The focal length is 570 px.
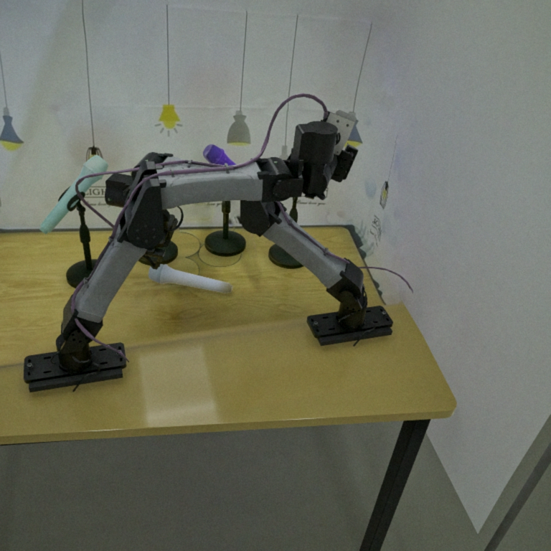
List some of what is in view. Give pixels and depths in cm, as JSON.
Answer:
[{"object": "white microphone", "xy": [169, 276], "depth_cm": 143.4}, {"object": "teal microphone", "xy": [100, 166], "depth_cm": 129.8}, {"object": "black microphone stand", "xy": [84, 266], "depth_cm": 145.6}]

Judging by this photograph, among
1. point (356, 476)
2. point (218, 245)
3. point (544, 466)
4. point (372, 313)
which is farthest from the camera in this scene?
point (356, 476)

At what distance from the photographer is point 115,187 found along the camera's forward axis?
4.131 ft

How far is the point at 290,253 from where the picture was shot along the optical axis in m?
1.252

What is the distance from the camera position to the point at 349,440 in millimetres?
2037

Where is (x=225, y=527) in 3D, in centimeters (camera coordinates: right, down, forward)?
(-15.2, 76.9, 174.4)

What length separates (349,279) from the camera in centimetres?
124.9

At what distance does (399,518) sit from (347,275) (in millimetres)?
983

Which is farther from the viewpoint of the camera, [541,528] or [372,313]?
[541,528]

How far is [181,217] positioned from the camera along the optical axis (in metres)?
1.326

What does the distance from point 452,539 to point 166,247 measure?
1.248 metres

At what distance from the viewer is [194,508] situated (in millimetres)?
1786

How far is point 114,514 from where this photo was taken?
1748 mm

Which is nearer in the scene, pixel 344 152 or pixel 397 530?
pixel 344 152

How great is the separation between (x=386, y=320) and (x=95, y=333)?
0.665 m

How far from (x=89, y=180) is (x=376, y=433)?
1.355 m

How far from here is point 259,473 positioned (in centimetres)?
190.0

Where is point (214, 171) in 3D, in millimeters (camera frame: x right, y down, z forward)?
(-106, -182, 999)
